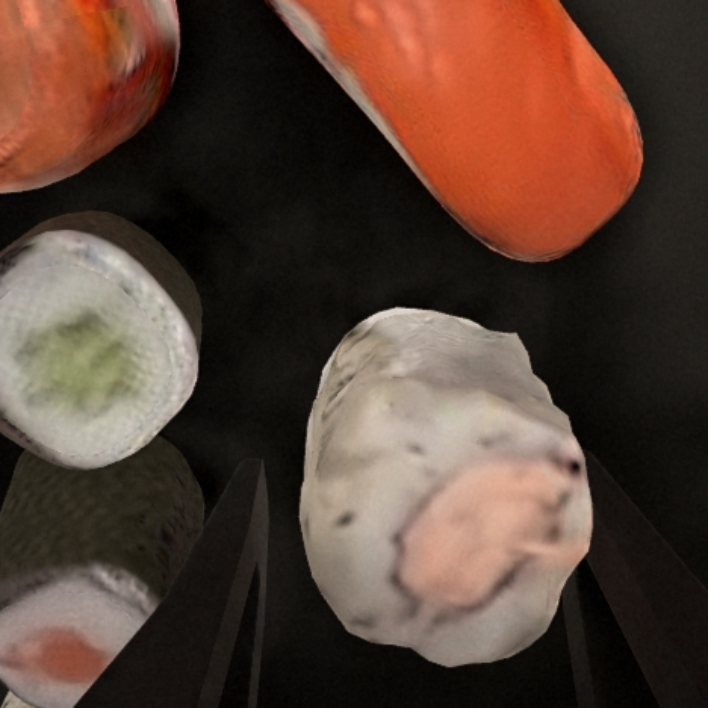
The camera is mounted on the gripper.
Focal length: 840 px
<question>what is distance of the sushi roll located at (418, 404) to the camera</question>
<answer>approx. 0.10 metres</answer>
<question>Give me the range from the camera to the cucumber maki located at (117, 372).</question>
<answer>approx. 0.10 metres</answer>
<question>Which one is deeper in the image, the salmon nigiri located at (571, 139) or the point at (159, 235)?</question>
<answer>the point at (159, 235)</answer>
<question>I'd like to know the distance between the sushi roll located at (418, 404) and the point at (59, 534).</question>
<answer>approx. 0.06 metres</answer>
